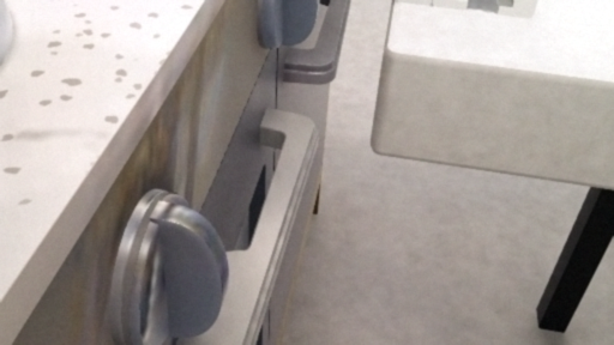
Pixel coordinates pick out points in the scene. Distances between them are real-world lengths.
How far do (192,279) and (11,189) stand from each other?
2.89 inches

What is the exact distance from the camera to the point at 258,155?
41.7cm

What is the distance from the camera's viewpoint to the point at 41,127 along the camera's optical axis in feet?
0.583

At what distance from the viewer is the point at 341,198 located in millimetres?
1062

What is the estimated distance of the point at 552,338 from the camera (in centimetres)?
87.6

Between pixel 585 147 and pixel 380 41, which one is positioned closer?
pixel 585 147

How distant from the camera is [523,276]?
95.7 cm

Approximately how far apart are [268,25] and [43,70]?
0.168 metres

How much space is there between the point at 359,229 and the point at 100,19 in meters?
0.812

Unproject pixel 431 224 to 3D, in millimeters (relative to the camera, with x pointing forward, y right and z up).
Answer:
(1028, 192, -81)

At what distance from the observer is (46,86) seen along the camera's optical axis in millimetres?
192

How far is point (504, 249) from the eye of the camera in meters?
0.995

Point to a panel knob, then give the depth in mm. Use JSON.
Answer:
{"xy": [175, 266], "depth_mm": 214}

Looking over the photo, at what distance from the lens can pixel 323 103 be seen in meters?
0.827

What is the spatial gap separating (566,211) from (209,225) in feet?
3.175

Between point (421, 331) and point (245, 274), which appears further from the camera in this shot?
point (421, 331)

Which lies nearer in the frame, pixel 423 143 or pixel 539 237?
pixel 423 143

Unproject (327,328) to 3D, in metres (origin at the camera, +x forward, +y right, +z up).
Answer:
(0.868, 0.027, -0.204)
